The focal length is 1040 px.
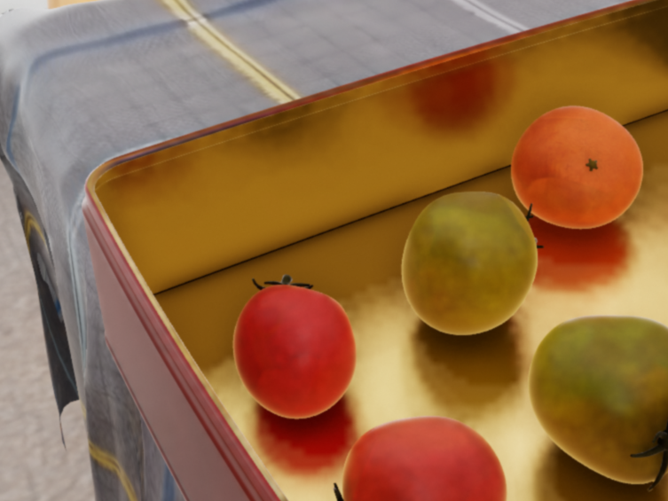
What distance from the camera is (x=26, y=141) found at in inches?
19.46

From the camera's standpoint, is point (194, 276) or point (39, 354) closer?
point (194, 276)

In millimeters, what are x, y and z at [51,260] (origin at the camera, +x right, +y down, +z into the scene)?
(-140, 5, 520)

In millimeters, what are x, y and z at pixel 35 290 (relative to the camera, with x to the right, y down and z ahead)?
(-383, 51, 1344)

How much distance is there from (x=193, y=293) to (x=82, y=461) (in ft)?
2.776

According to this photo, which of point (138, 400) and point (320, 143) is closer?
point (138, 400)

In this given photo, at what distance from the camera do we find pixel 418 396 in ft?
0.873

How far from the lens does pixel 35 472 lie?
108.9cm

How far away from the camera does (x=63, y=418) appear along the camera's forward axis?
1.150m

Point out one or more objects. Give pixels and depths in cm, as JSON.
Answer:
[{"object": "red tomato", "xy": [284, 319], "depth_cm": 24.8}, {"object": "orange mandarin", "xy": [586, 187], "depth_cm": 30.1}, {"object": "green tomato", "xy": [459, 234], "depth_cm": 26.1}]

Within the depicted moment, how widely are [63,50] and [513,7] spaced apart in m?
0.202

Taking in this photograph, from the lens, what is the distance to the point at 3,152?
0.594m

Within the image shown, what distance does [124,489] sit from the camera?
35.6 cm

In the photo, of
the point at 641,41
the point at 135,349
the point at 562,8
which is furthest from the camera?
the point at 562,8

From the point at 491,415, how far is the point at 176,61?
0.248 metres

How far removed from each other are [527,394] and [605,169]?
0.078 meters

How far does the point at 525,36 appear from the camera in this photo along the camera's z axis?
1.064 feet

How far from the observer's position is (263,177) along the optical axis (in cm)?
30.7
